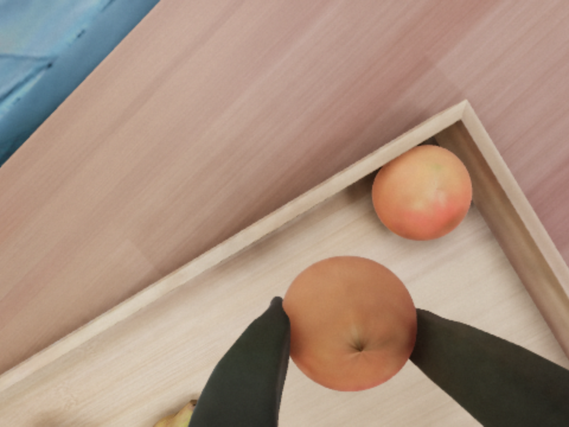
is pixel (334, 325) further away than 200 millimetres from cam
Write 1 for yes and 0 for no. 0
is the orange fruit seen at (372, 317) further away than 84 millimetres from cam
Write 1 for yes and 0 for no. 1
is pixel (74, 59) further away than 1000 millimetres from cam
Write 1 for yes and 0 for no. 0
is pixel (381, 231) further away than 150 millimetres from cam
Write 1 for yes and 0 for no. 1
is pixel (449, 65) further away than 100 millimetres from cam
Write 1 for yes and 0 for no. 1
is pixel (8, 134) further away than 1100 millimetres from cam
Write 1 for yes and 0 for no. 0
